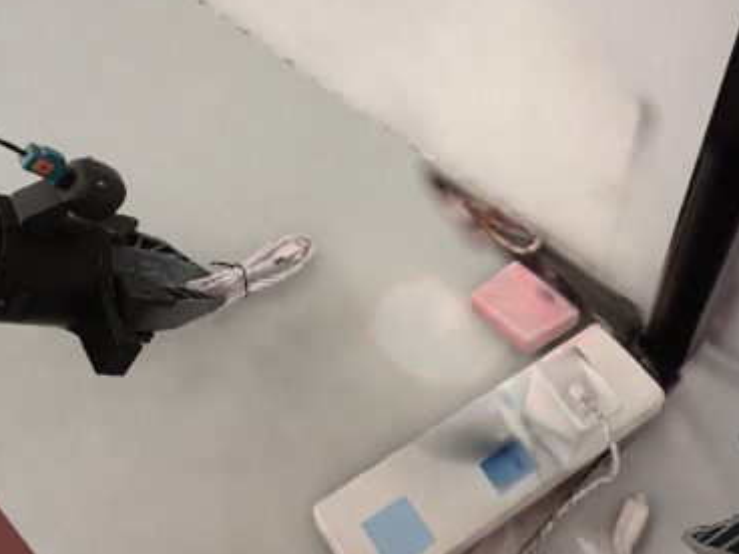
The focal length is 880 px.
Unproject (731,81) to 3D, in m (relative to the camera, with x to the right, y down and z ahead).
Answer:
(0.167, -0.090, 0.400)

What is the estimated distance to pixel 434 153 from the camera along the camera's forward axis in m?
0.697

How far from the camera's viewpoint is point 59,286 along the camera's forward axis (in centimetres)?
48.1

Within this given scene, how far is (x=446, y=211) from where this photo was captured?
65.9cm

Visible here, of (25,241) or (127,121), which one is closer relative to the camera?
(25,241)

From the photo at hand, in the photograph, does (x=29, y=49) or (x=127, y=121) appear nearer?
(x=127, y=121)

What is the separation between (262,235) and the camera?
2.157ft

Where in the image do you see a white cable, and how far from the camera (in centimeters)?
[627,520], 50.4 centimeters

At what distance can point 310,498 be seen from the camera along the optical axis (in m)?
0.533

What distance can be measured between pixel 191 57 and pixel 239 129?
0.351 ft

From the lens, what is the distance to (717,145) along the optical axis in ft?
1.410

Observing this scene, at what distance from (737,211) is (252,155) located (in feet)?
1.281

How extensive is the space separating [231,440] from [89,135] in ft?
1.032

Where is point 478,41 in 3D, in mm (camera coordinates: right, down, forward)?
(71, -154, 571)

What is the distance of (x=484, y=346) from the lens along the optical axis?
1.925ft

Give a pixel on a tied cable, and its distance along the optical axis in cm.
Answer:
(227, 280), 58.8 cm

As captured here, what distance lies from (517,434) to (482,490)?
0.133ft

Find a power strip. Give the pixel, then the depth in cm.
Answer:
(490, 440), 51.8 cm

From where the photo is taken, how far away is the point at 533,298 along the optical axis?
58.3cm

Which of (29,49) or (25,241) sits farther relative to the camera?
(29,49)
